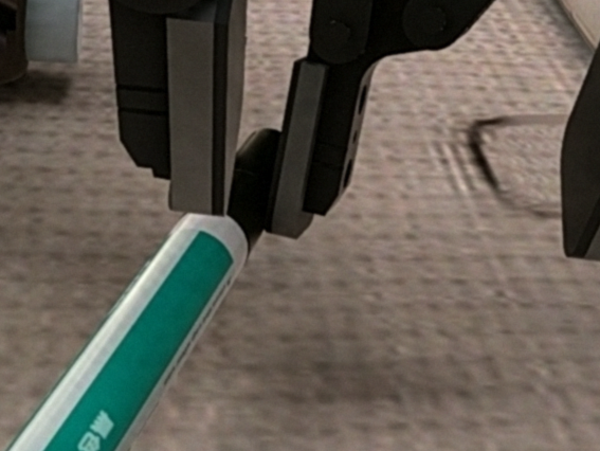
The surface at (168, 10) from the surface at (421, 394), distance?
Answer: 6.7 inches
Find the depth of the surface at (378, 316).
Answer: 12.3 inches
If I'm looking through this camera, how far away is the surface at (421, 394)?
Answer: 11.3 inches
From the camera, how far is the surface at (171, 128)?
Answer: 5.9 inches
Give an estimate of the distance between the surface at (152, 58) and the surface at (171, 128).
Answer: 0.3 inches
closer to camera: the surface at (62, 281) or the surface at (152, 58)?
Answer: the surface at (152, 58)
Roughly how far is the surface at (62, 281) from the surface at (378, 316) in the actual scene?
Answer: 3.0 inches
